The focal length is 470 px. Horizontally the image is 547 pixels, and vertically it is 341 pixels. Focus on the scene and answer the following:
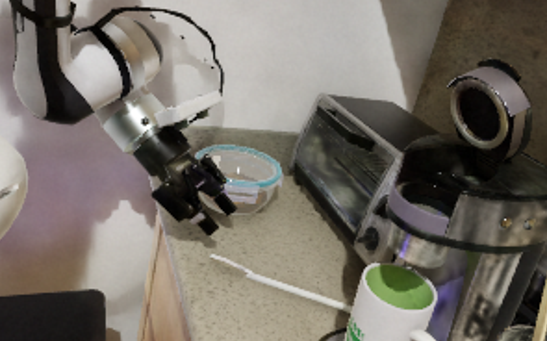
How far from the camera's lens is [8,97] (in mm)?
870

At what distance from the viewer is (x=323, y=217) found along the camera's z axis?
0.966 meters

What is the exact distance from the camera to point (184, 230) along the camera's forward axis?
841 mm

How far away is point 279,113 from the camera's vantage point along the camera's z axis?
104.5cm

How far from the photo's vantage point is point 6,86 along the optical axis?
861 mm

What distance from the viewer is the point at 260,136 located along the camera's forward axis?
1.036m

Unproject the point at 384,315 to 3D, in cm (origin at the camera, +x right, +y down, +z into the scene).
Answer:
(11.8, 14.8, 48.5)

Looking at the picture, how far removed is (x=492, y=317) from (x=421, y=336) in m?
0.090

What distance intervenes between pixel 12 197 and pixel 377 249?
1.785 feet

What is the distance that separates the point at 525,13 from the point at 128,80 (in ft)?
2.400

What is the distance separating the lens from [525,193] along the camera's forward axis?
0.432m

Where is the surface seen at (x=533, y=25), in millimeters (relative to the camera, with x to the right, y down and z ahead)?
(504, -282, 824)

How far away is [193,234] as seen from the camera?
2.742 ft
